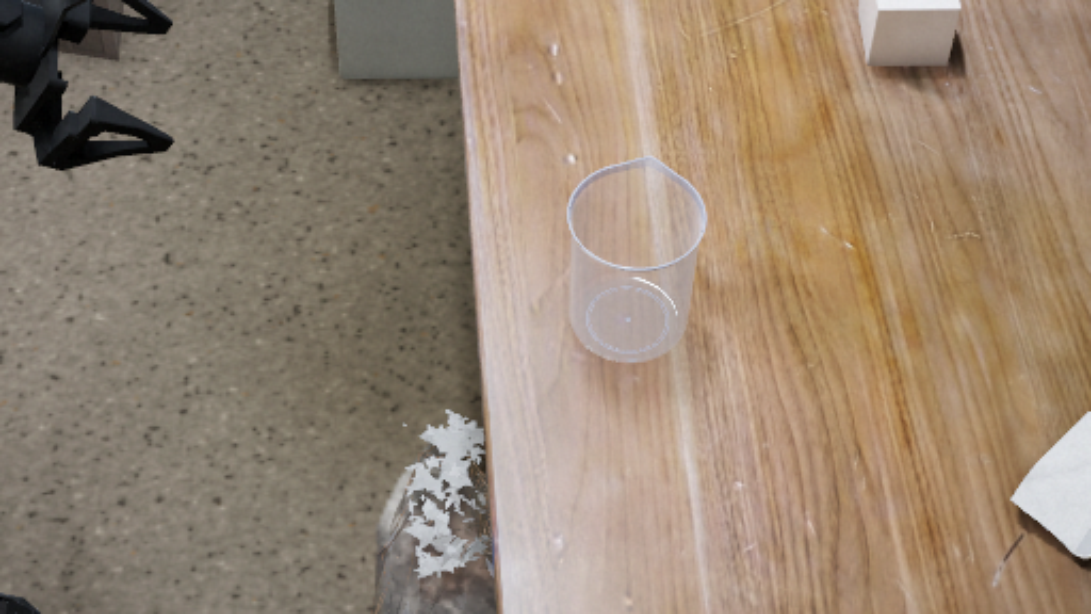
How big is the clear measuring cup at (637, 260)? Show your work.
Actual size ~ 11.5 cm
Opposite edges: (635, 160), (640, 362)
Apparent size = sqrt((640 - 635)**2 + (362 - 160)**2) = 202 px
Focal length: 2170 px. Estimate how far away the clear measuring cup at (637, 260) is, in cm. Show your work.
Depth = focal length * actual size / apparent size = 2170 * 11.5 / 202 = 123.5 cm
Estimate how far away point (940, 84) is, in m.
1.376
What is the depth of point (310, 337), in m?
2.326
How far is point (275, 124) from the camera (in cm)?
251.2
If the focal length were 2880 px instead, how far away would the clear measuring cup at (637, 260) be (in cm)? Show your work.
Depth = focal length * actual size / apparent size = 2880 * 11.5 / 202 = 164.0 cm
